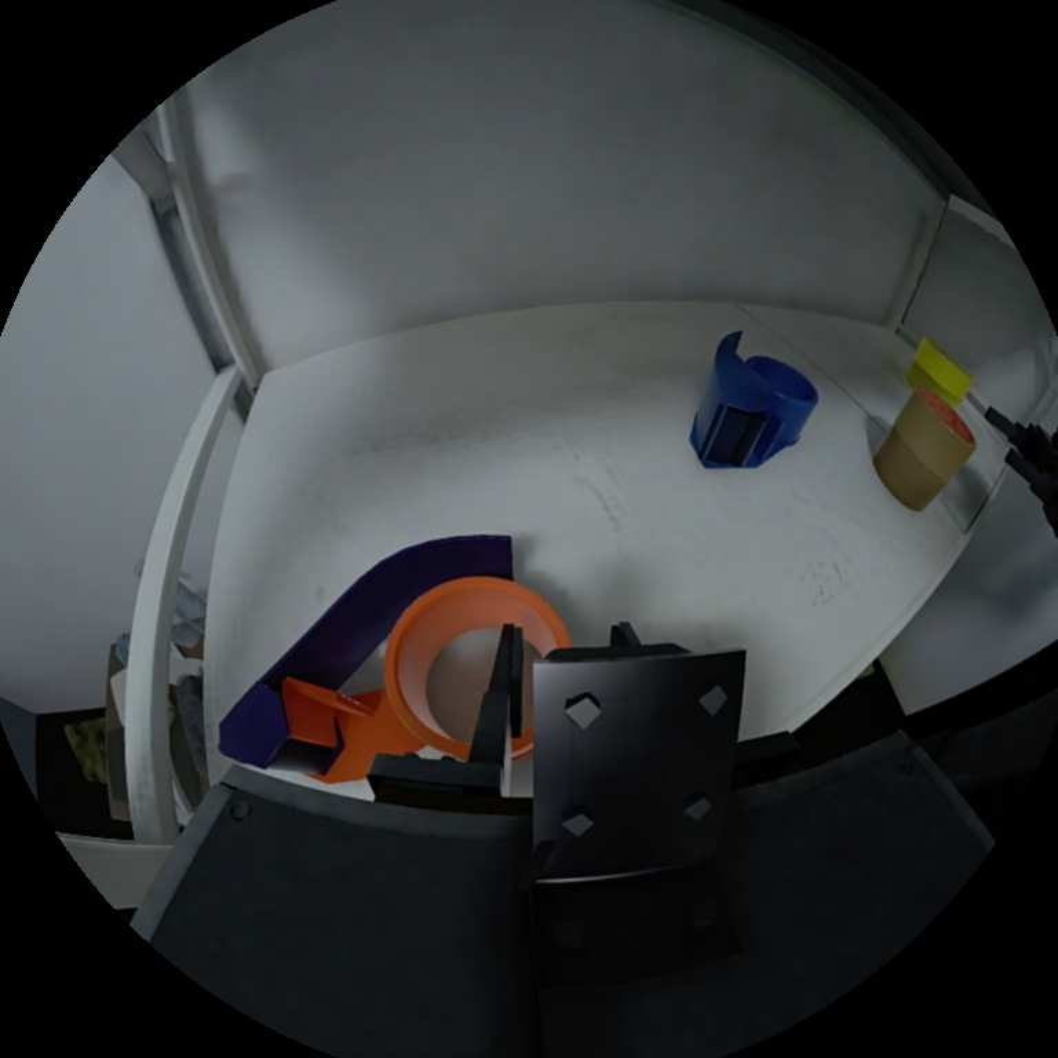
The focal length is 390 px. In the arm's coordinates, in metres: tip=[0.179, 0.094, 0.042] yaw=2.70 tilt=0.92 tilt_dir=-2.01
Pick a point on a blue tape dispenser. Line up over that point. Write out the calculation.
Blue tape dispenser: at (756, 389)
Spot straight below the gripper: (565, 644)
Offset right in the image ≈ 0.150 m
Offset up in the image ≈ 0.172 m
Image right, in the arm's axes = (cos(yaw), sin(yaw)) = (cos(2.70), sin(2.70)) = (-0.904, 0.427)
Image up, in the arm's axes = (-sin(yaw), cos(yaw)) = (-0.427, -0.904)
Move = offset right * image right + offset up * image up = 0.150 * (-0.904, 0.427) + 0.172 * (-0.427, -0.904) = (-0.209, -0.091) m
Target = tip + move = (0.179, 0.094) + (-0.209, -0.091) = (-0.030, 0.003) m
Distance to move = sqrt((-0.209)^2 + (-0.091)^2) = 0.228 m
Lined up before the move (within 0.02 m)? 0.228 >= 0.02, so no
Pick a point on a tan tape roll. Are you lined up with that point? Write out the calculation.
Tan tape roll: at (904, 473)
Spot straight below the gripper: (565, 644)
Offset right in the image ≈ 0.338 m
Offset up in the image ≈ 0.135 m
Image right, in the arm's axes = (cos(yaw), sin(yaw)) = (cos(2.70), sin(2.70)) = (-0.904, 0.427)
Image up, in the arm's axes = (-sin(yaw), cos(yaw)) = (-0.427, -0.904)
Move = offset right * image right + offset up * image up = 0.338 * (-0.904, 0.427) + 0.135 * (-0.427, -0.904) = (-0.363, 0.022) m
Target = tip + move = (0.179, 0.094) + (-0.363, 0.022) = (-0.184, 0.116) m
Distance to move = sqrt((-0.363)^2 + 0.022^2) = 0.364 m
Lined up (within 0.02 m)? 0.364 >= 0.02, so no
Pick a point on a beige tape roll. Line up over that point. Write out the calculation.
Beige tape roll: at (919, 422)
Spot straight below the gripper: (565, 644)
Offset right in the image ≈ 0.336 m
Offset up in the image ≈ 0.155 m
Image right, in the arm's axes = (cos(yaw), sin(yaw)) = (cos(2.70), sin(2.70)) = (-0.904, 0.427)
Image up, in the arm's axes = (-sin(yaw), cos(yaw)) = (-0.427, -0.904)
Move = offset right * image right + offset up * image up = 0.336 * (-0.904, 0.427) + 0.155 * (-0.427, -0.904) = (-0.370, 0.003) m
Target = tip + move = (0.179, 0.094) + (-0.370, 0.003) = (-0.191, 0.097) m
Distance to move = sqrt((-0.370)^2 + 0.003^2) = 0.370 m
Lined up before the move (within 0.02 m)? 0.370 >= 0.02, so no
